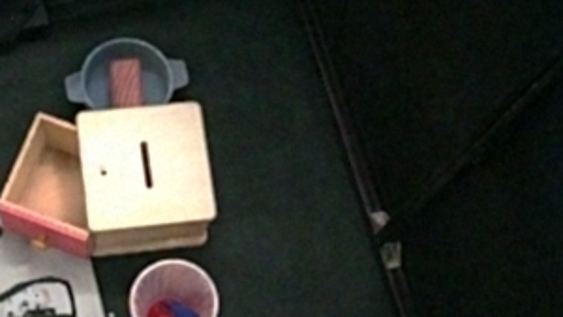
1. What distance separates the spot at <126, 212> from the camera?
1.15 metres.
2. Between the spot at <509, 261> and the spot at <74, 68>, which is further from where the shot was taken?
The spot at <74, 68>.
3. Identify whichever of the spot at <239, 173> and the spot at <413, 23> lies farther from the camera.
The spot at <239, 173>.
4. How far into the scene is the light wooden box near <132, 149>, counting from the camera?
1.18 metres.
